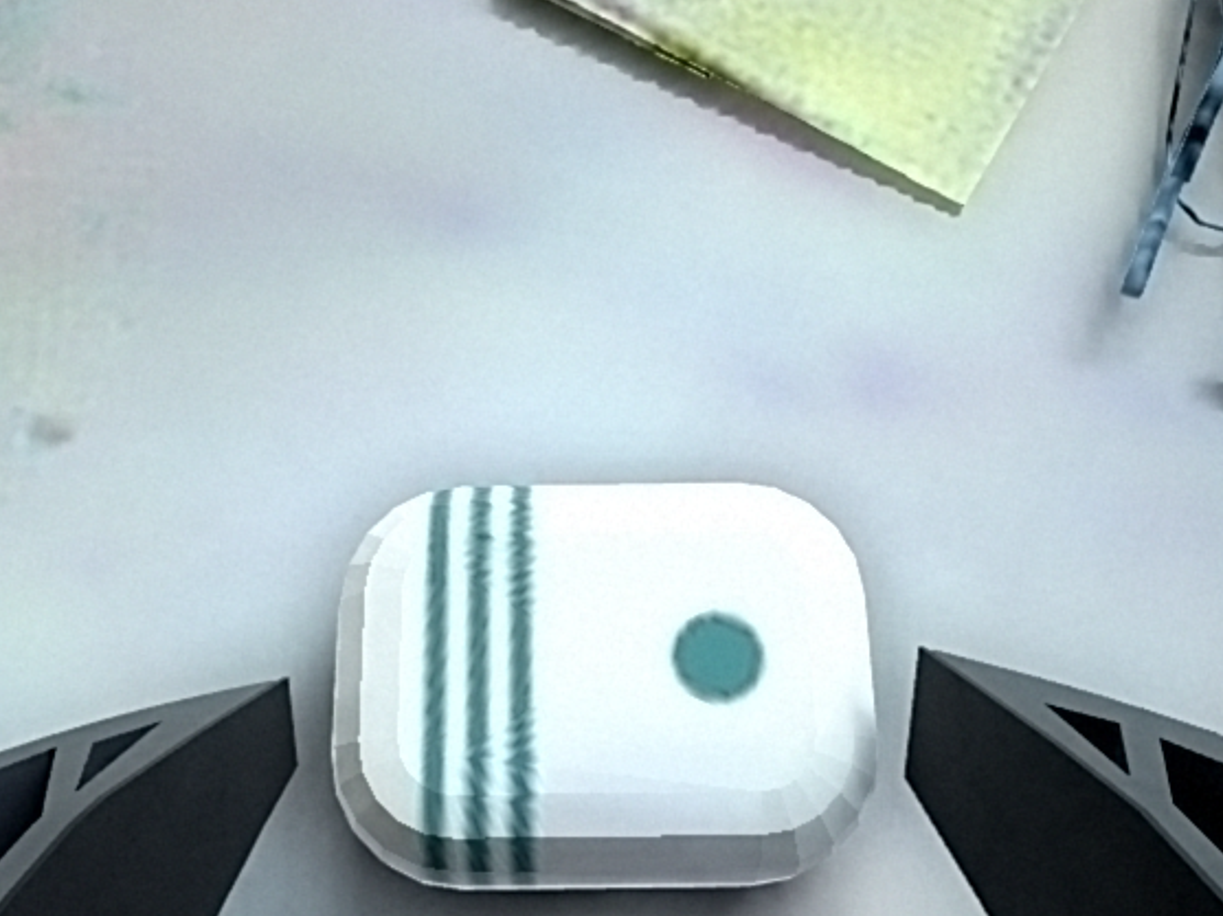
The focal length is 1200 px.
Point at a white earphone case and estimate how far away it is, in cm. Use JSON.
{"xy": [646, 686], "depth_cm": 12.7}
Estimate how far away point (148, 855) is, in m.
0.097
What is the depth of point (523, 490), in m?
0.137
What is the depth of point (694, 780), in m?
0.123
